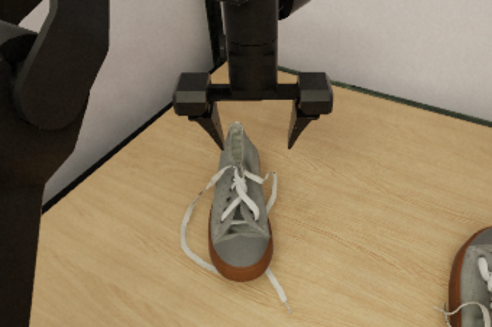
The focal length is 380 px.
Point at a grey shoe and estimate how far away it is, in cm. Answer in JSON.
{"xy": [245, 245], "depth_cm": 48.1}
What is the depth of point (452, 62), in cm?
69.6
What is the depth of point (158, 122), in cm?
73.1
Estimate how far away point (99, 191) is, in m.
0.607
